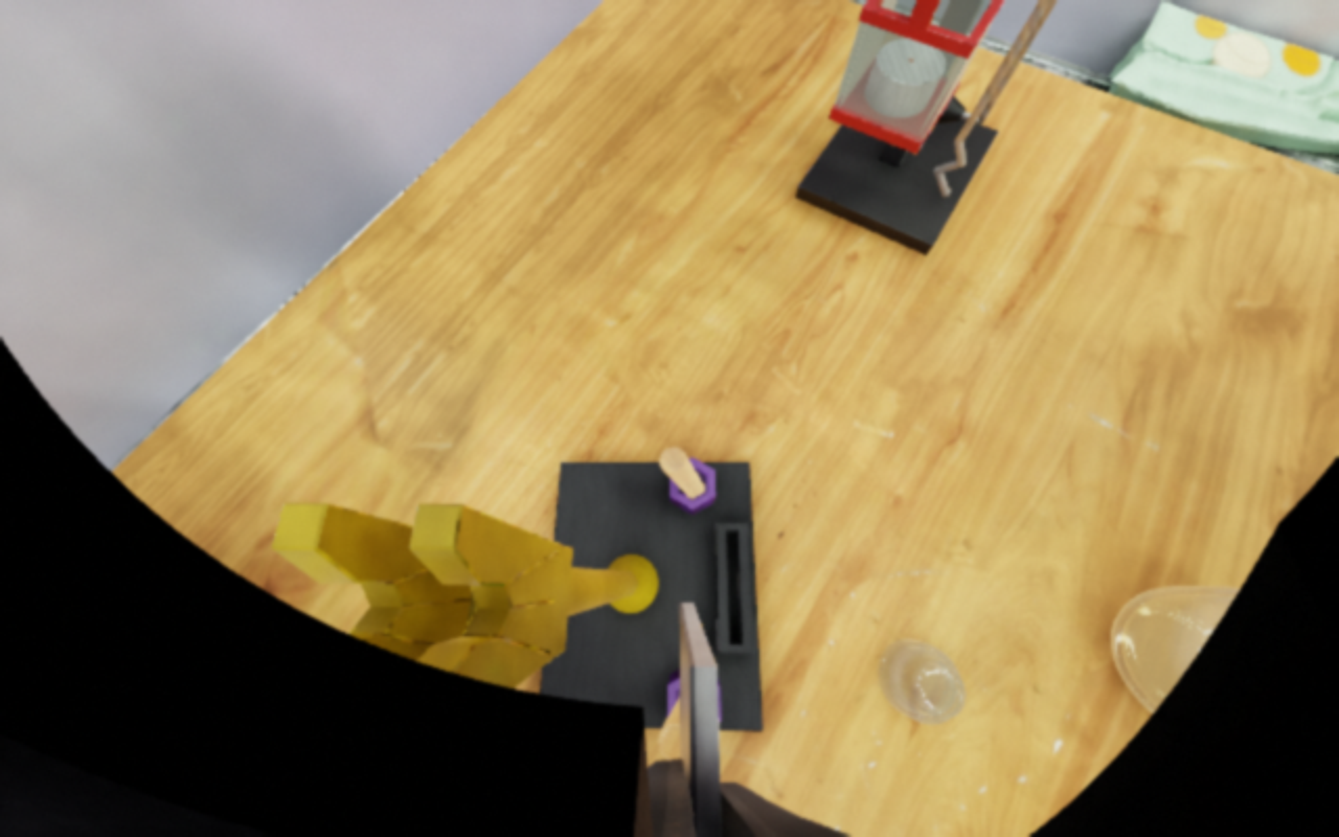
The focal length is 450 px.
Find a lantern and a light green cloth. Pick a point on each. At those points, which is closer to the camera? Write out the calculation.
Lantern: at (898, 109), depth ≈ 20.8 cm
Light green cloth: at (1268, 84), depth ≈ 35.4 cm
Comparison: 20.8 < 35.4
Answer: lantern
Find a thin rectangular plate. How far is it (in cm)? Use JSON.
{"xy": [701, 762], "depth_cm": 7.6}
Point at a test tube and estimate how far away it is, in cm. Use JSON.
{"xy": [685, 469], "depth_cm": 20.7}
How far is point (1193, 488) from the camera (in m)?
0.276
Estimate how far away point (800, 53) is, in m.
0.418
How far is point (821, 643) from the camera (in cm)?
25.8
